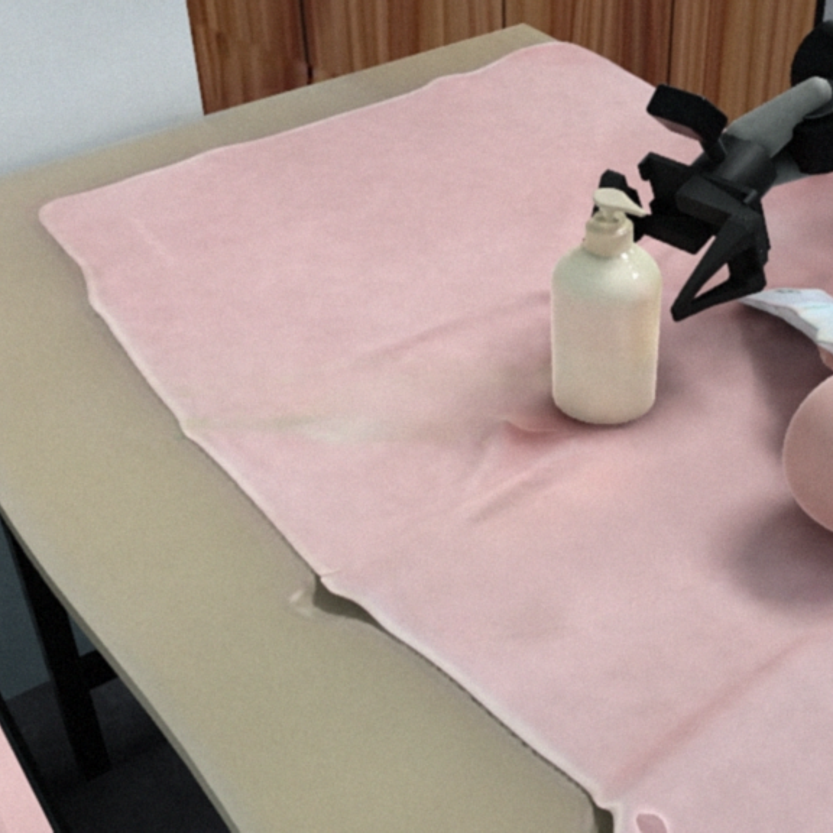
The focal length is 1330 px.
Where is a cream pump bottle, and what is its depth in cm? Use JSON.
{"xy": [603, 363], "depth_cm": 94.7}
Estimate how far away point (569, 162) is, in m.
1.32
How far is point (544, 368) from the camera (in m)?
1.05
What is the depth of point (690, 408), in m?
0.99
